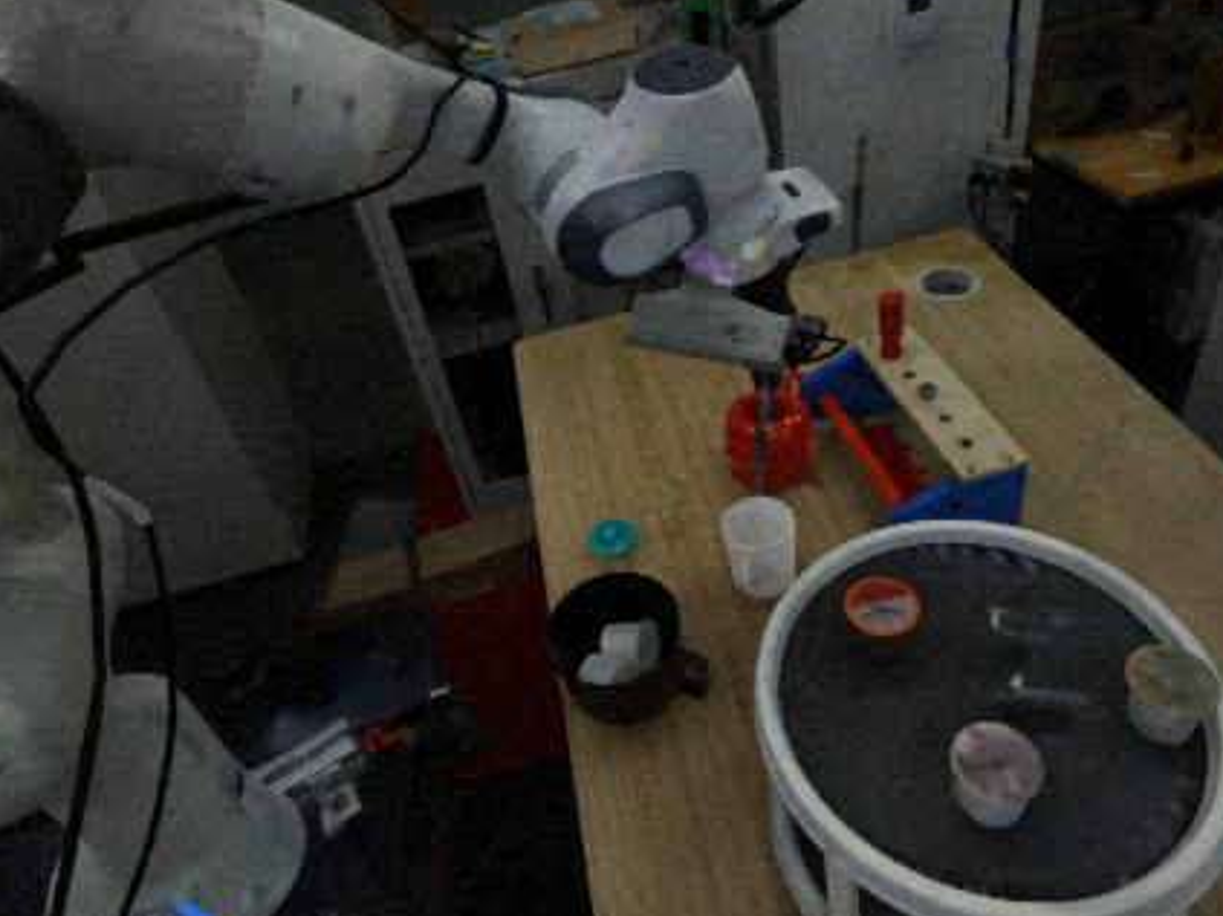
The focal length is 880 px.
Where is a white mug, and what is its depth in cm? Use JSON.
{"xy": [770, 521], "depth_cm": 92.7}
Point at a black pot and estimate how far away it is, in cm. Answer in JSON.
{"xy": [585, 631], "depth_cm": 88.5}
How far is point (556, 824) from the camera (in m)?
1.593
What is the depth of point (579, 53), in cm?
160.4
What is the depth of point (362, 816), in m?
0.874
